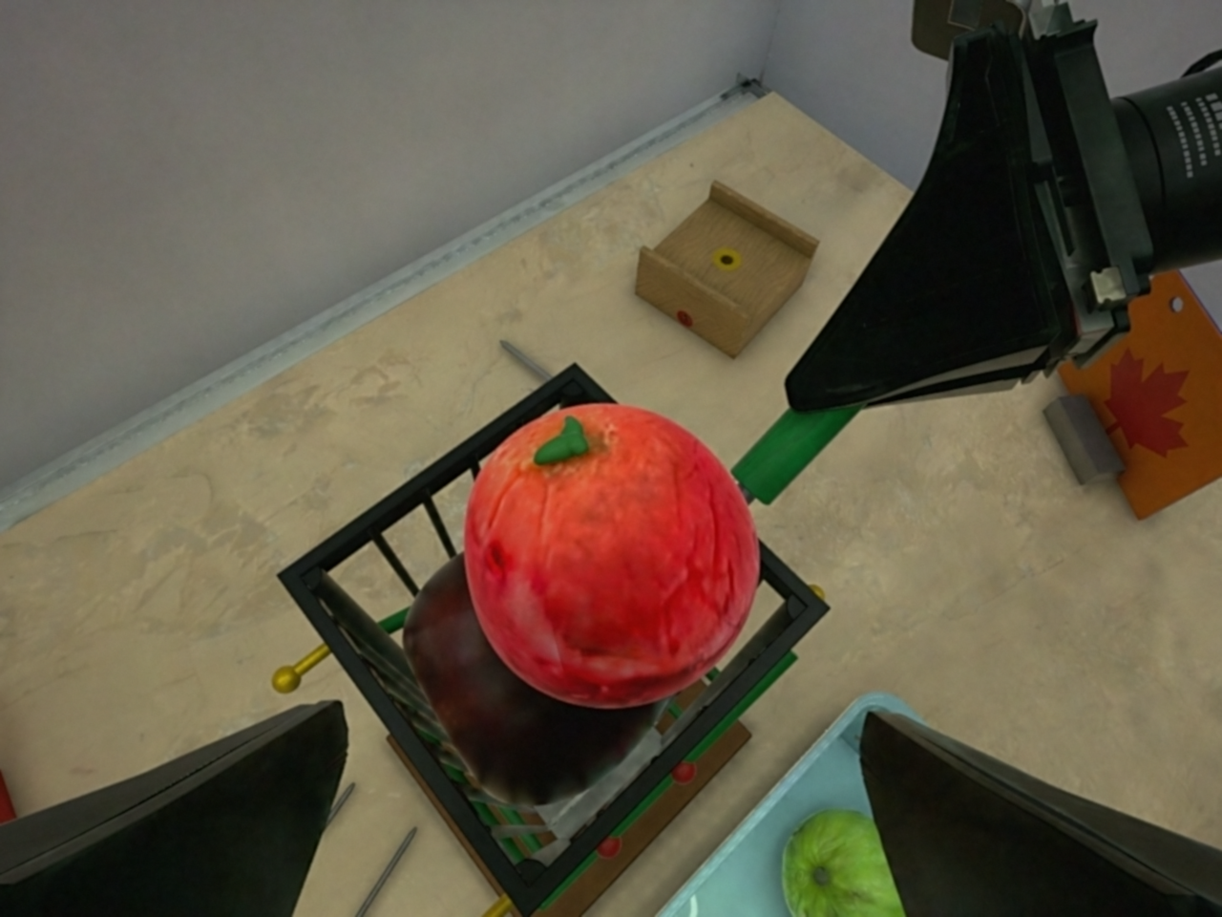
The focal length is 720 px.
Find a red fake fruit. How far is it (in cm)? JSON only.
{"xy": [624, 596], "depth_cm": 13.2}
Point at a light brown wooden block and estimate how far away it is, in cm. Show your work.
Position in the image: (744, 273)
Opposite edges: (682, 325), (761, 206)
Span in the image = √((761 - 682)² + (325 - 206)²) = 143 px
Actual span ≈ 12.1 cm
Distance from the camera = focal length · actual span / span in the image = 720 · 12.1 / 143 = 60.9 cm
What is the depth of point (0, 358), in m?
0.47
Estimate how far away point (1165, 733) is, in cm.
48.0
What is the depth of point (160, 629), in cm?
48.6
